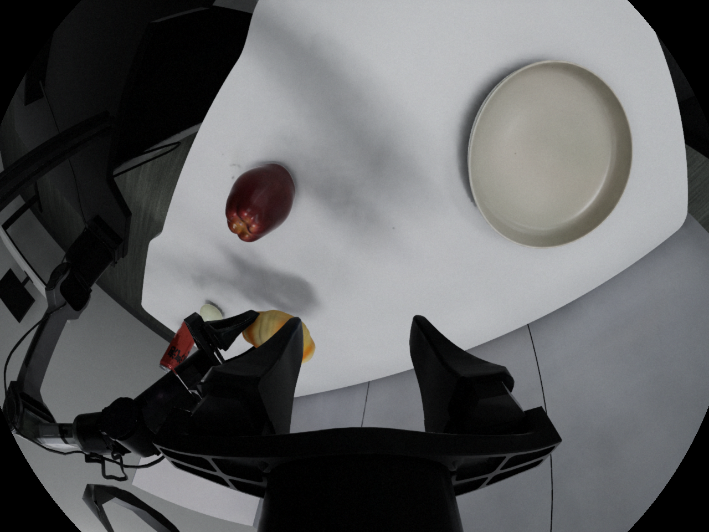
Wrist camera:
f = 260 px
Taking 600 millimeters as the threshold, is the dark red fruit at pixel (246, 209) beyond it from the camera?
no
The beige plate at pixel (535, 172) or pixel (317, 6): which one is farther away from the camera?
the beige plate at pixel (535, 172)
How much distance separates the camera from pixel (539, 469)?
approximately 225 millimeters
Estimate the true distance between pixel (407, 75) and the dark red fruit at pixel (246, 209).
approximately 199 millimeters
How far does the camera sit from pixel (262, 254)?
approximately 377 millimeters
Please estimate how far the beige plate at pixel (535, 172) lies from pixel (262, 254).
approximately 377 millimeters
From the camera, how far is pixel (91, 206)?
approximately 358 millimeters
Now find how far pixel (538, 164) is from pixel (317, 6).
approximately 272 millimeters
